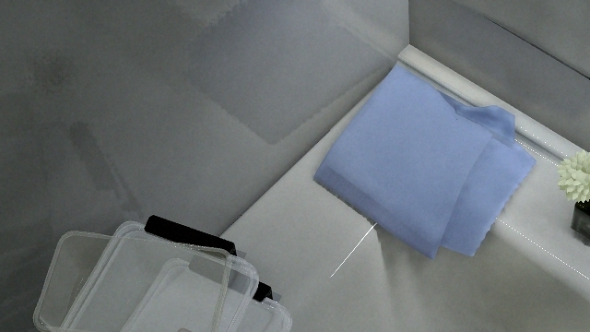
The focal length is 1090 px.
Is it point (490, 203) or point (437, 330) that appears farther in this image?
point (437, 330)

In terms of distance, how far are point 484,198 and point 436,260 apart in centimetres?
8.4

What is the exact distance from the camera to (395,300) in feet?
3.443

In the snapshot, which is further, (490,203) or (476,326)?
(476,326)

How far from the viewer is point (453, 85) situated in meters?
1.072

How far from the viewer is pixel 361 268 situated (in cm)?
101.5

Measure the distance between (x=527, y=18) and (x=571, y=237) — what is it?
333mm

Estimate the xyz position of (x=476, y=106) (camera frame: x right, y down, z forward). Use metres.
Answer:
(0.177, -0.058, 1.061)

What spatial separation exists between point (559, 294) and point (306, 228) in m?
0.238

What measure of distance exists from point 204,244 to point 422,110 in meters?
0.310

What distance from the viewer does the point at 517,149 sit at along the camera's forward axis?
1.033 metres

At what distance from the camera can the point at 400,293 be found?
1051mm

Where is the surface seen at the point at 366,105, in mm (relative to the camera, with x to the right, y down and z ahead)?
(70, -59, 1069)

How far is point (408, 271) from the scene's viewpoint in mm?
1049

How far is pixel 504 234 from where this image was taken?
3.273 feet

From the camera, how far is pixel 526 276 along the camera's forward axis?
100.1 centimetres
